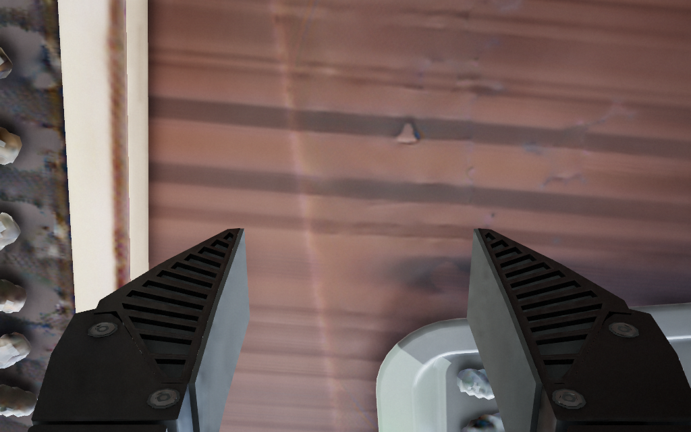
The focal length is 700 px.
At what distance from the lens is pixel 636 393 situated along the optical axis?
0.121m

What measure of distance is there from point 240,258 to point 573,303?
0.081 metres

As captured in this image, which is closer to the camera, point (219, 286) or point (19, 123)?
point (219, 286)

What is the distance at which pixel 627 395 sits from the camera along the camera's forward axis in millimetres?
120

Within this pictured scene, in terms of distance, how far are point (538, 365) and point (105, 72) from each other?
14.2 centimetres

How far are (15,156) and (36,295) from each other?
2.24 inches

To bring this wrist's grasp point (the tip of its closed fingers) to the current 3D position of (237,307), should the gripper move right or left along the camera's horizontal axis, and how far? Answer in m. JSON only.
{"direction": "left", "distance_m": 0.030}

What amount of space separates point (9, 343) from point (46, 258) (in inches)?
1.38

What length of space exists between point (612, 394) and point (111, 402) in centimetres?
8.6

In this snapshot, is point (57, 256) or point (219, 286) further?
point (57, 256)

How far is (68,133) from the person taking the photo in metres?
0.206

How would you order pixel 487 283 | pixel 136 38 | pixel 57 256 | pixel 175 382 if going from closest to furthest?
pixel 175 382 < pixel 487 283 < pixel 136 38 < pixel 57 256

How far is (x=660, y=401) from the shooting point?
0.119 meters

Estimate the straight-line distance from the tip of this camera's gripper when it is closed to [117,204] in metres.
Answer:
0.079

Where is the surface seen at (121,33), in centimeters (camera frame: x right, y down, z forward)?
(-6.2, -5.0, 19.3)

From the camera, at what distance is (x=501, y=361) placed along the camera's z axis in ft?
0.501

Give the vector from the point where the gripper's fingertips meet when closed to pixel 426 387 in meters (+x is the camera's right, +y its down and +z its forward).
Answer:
(0.027, 0.051, 0.072)

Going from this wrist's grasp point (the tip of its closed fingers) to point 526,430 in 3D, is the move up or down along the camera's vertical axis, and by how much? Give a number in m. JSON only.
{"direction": "down", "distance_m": 0.026}

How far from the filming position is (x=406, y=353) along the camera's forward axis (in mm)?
246

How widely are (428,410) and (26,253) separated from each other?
0.520ft

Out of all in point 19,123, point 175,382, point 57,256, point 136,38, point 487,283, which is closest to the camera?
point 175,382

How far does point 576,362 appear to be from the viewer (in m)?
0.129

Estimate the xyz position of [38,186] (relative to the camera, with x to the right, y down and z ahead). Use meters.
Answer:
(-0.103, -0.010, 0.235)

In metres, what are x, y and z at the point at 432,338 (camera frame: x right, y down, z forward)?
(0.030, 0.043, 0.243)

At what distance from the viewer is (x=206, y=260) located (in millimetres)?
167

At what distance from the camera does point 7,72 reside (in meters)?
0.213

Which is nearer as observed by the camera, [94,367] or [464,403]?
[94,367]
